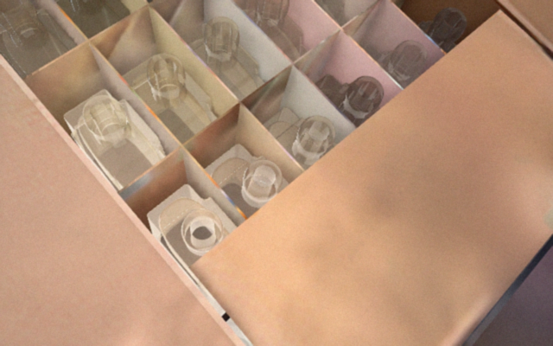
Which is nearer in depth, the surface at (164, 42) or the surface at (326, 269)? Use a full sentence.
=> Of the surface at (164, 42) and the surface at (326, 269), the lower depth value goes to the surface at (326, 269).
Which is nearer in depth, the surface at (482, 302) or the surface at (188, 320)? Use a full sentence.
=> Of the surface at (482, 302) and the surface at (188, 320), the lower depth value goes to the surface at (188, 320).
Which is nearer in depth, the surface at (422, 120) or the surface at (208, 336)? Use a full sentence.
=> Of the surface at (422, 120) and the surface at (208, 336), the lower depth value goes to the surface at (208, 336).
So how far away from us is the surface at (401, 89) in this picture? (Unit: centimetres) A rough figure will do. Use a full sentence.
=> The surface at (401, 89) is at a depth of 35cm.
